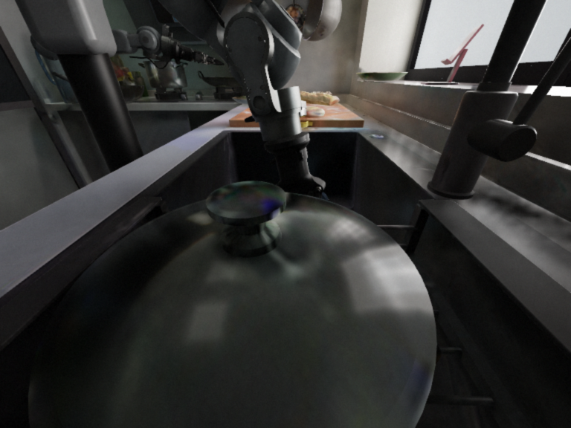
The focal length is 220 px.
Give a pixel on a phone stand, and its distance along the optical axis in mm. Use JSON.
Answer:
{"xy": [454, 56], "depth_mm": 543}

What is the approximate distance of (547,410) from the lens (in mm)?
150

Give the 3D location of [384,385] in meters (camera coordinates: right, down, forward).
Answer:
(0.044, 0.076, 0.098)

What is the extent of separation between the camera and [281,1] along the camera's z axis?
40.53 inches

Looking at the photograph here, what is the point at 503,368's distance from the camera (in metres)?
0.181

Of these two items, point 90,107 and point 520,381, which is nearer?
point 520,381

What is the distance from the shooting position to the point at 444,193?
27.6 centimetres

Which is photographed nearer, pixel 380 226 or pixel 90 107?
pixel 380 226

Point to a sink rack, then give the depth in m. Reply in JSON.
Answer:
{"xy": [485, 248], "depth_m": 0.189}

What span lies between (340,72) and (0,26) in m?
1.758

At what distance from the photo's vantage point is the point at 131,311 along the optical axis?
117 mm

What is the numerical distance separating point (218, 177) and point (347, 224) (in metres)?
0.406

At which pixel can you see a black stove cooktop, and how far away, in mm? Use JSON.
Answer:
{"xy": [160, 95], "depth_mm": 1460}

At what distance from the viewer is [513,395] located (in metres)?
0.173

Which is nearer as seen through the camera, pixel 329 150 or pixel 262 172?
pixel 329 150

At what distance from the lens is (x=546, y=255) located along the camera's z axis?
0.186 m

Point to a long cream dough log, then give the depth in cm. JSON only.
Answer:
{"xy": [334, 99], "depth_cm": 95.7}

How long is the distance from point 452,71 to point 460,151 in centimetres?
49.6

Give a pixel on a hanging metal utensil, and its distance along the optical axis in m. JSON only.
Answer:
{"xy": [317, 17], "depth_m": 1.053}

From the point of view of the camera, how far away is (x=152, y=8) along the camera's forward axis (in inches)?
55.47

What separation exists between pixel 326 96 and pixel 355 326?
1.038m

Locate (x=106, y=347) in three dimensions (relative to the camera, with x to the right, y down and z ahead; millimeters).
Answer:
(-86, 64, 106)
